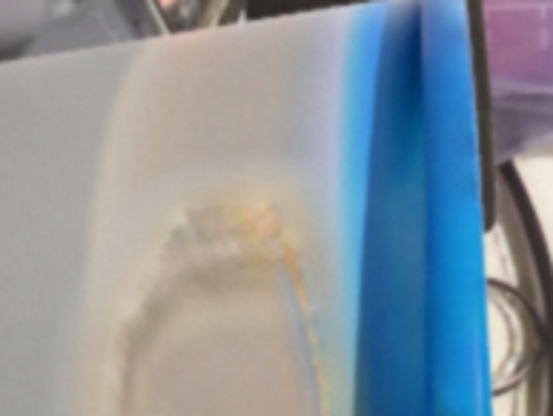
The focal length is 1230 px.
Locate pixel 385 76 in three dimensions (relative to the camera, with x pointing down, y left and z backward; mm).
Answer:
(-24, -20, -226)

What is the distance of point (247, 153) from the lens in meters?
0.22

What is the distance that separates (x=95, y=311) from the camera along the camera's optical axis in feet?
0.72

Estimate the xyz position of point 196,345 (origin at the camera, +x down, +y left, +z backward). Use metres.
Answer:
(0.023, 0.013, -0.211)

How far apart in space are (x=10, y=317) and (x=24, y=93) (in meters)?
0.05

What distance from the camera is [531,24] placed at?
56.3 centimetres

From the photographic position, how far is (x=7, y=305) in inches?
8.82

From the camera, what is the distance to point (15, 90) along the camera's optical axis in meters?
0.26

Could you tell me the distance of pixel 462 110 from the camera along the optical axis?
199mm

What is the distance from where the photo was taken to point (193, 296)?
21.3 cm

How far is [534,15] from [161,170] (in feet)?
1.22

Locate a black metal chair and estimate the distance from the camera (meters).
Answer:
(537, 259), 0.609 meters

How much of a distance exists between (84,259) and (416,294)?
6.0 centimetres

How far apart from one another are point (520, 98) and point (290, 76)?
1.292ft

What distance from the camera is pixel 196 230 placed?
218 millimetres
